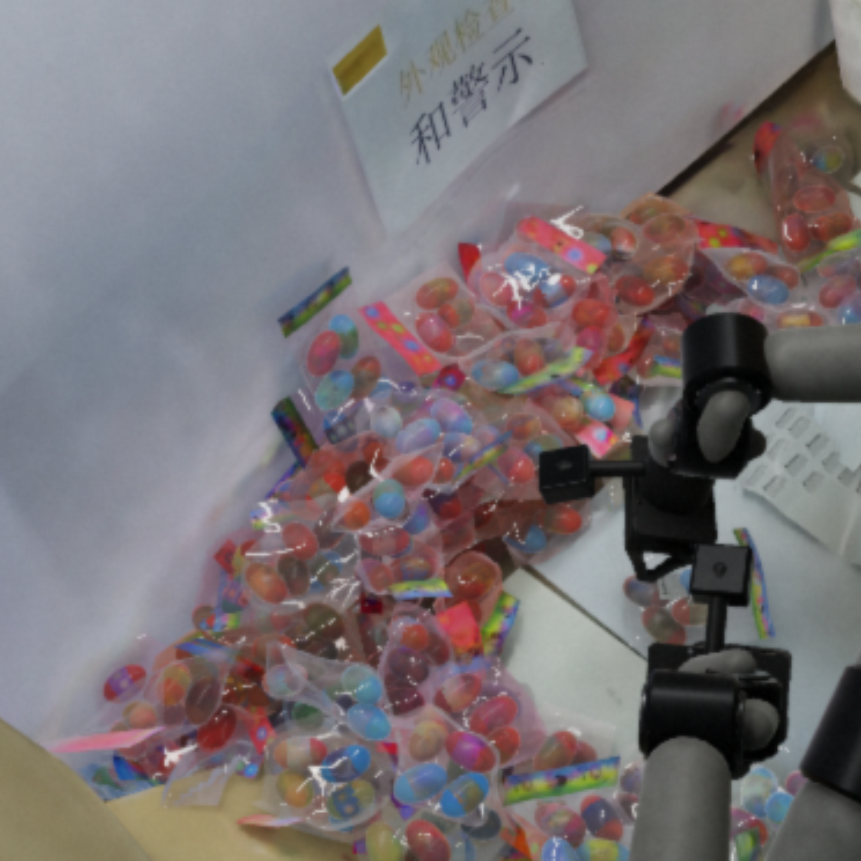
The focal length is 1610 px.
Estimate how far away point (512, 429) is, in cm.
144.2
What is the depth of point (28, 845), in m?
0.98
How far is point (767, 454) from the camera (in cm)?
151.0
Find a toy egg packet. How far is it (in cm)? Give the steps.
Position in the image: (572, 825)
Opposite edges: (527, 842), (629, 826)
Span in pixels = sqrt((629 - 527)^2 + (842 - 826)^2) = 103 px
Physical span ≈ 8.4 cm
Distance from the camera = focal length * physical span / span in pixels = 1610 * 8.4 / 103 = 131.3 cm
